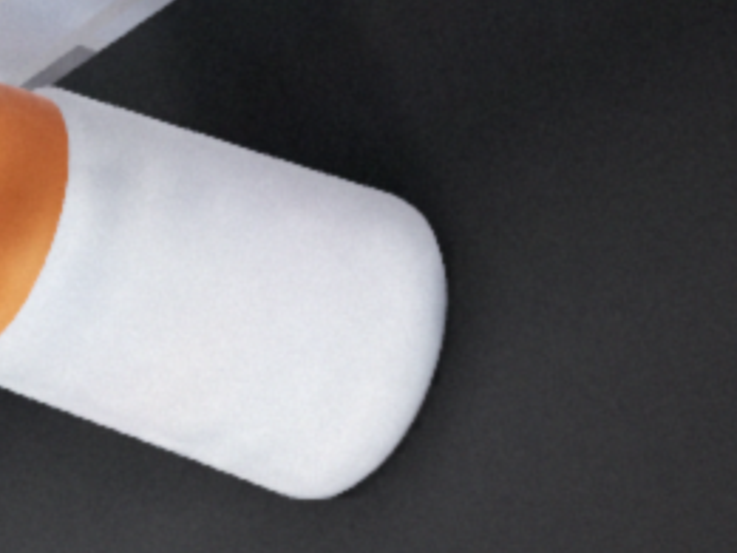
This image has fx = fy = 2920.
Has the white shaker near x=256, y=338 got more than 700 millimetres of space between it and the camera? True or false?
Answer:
False.
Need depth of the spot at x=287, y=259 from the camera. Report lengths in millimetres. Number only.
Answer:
298
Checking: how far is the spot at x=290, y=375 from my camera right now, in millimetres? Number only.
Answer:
300
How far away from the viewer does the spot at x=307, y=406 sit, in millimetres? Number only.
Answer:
302
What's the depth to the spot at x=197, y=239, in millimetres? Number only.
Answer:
293
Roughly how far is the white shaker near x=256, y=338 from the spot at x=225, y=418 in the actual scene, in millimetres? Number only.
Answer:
10
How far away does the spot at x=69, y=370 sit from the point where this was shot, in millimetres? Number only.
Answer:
293
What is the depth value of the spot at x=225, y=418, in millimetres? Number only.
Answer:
301
